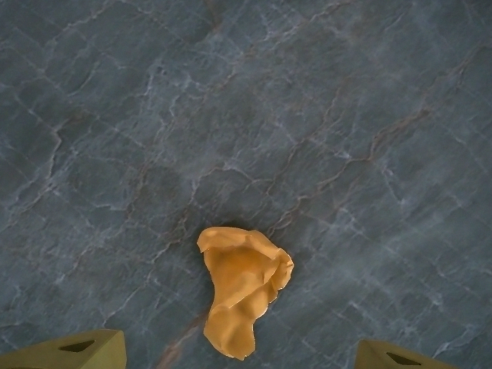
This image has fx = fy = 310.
Input: Tell me how to nudge the arm so it's aiming right at the point at [336, 362]. A rough figure will do.
Output: Right by 0.04 meters, down by 0.04 meters
Input: Report the distance the yellow-orange paper scrap lies ahead of the fingertips along the gripper's heading. A rough figure will do.
Output: 0.02 meters
Input: Give the straight-line distance between the point at [245, 187] and the tool tip. A rough figure will do.
Output: 0.06 meters
Input: Measure the sideways offset of the point at [71, 22] from the jaws. A rough figure will do.
Output: Left by 0.07 meters
Input: please estimate depth for the point at [71, 22]
A rough figure will do.
Output: 0.12 meters
